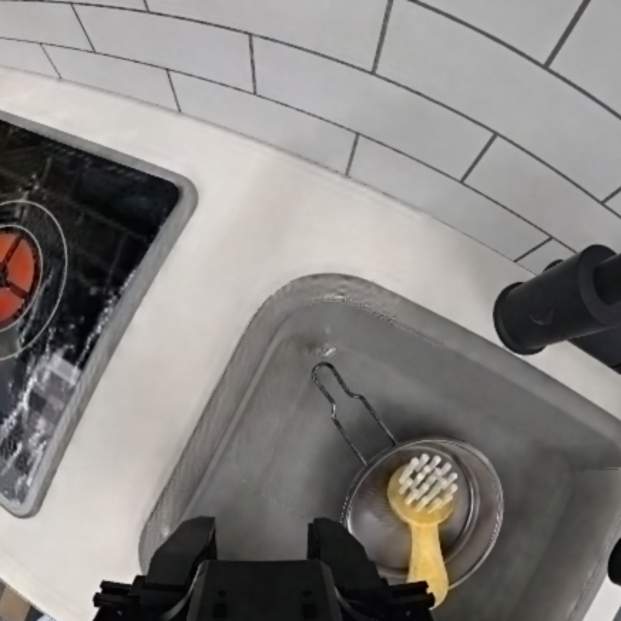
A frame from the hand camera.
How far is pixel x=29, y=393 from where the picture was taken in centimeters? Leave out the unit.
16.6
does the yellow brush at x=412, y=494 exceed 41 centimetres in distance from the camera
no
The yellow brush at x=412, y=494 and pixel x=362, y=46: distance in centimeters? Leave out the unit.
20.7
